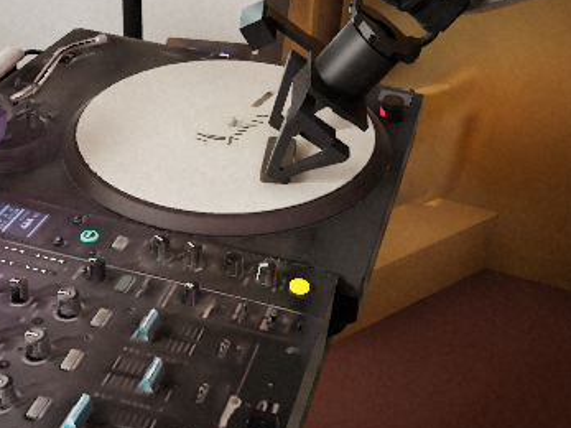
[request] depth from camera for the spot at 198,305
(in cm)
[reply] 63.8
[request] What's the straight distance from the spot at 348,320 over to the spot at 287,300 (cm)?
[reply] 8.7
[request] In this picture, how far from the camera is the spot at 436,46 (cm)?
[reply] 184.0
